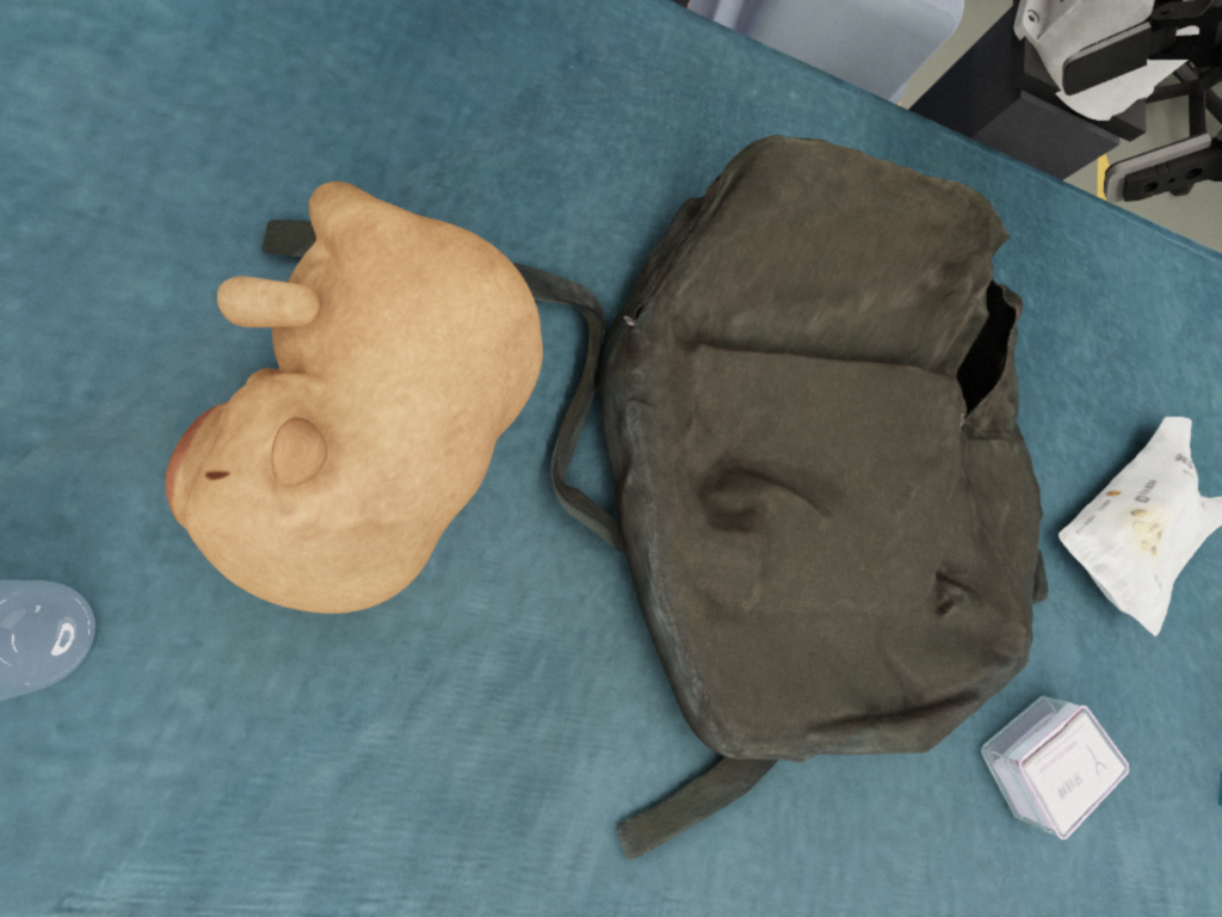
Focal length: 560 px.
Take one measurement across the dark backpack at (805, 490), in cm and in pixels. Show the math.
Actual size ~ 39.5 cm
Edges: (742, 149), (854, 754)
Apparent size = sqrt((854 - 742)**2 + (754 - 149)**2) = 615 px
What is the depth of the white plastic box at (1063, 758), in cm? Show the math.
Actual size ~ 9.3 cm
Edges: (1008, 805), (1101, 727)
Apparent size = sqrt((1101 - 1008)**2 + (805 - 727)**2) = 121 px
Depth = focal length * actual size / apparent size = 560 * 9.3 / 121 = 43.0 cm
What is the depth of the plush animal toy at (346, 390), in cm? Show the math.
Actual size ~ 18.5 cm
Edges: (237, 586), (442, 220)
Apparent size = sqrt((442 - 237)**2 + (586 - 220)**2) = 420 px
Depth = focal length * actual size / apparent size = 560 * 18.5 / 420 = 24.7 cm
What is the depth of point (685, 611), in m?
0.353
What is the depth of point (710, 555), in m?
0.358
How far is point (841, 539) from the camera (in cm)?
39.2
